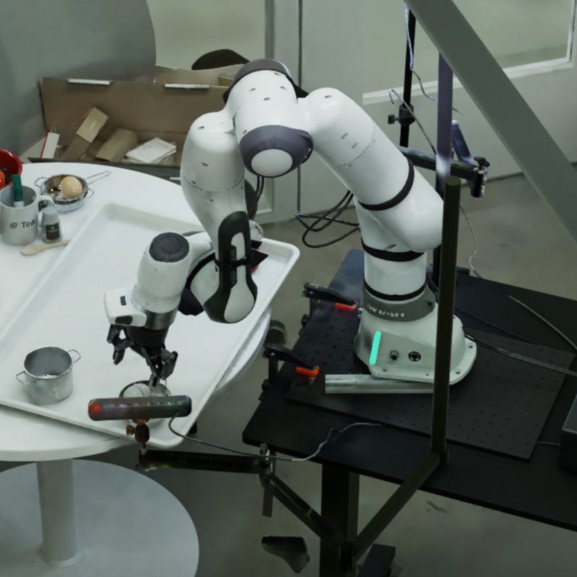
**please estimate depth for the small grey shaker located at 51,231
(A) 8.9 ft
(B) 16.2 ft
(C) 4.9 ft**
B

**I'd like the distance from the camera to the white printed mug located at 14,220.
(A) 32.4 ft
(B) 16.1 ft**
B

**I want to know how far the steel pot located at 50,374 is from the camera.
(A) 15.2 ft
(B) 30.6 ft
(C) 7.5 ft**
A

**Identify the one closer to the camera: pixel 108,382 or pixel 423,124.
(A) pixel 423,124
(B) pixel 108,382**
B

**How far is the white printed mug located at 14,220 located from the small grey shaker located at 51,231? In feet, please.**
0.3 ft

